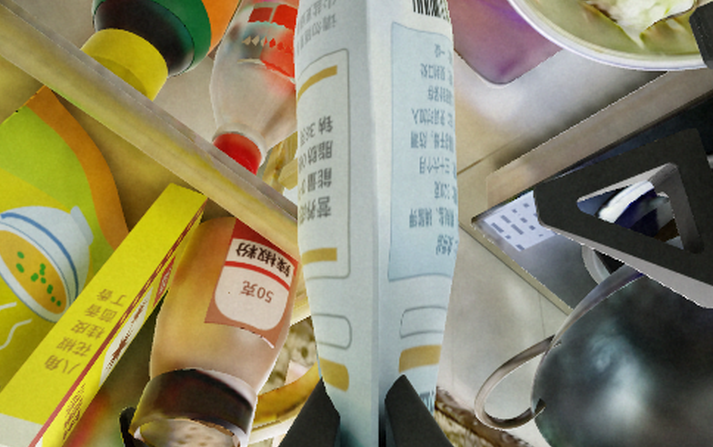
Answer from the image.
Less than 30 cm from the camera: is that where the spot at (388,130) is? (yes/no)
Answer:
yes
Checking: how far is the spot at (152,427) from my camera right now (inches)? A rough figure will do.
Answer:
Estimated at 9 in.
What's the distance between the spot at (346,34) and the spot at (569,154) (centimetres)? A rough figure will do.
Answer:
Roughly 47 cm in a straight line.
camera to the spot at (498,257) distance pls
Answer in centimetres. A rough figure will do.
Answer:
Approximately 75 cm.
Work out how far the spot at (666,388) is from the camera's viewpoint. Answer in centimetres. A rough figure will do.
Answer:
The depth is 58 cm.
